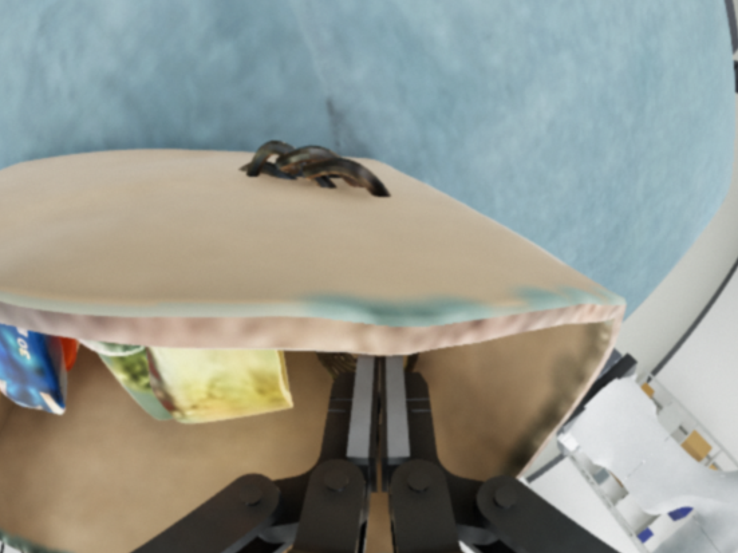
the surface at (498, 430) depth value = 3 inches
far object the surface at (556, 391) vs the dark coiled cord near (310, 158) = the dark coiled cord near (310, 158)
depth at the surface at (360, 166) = 3 inches
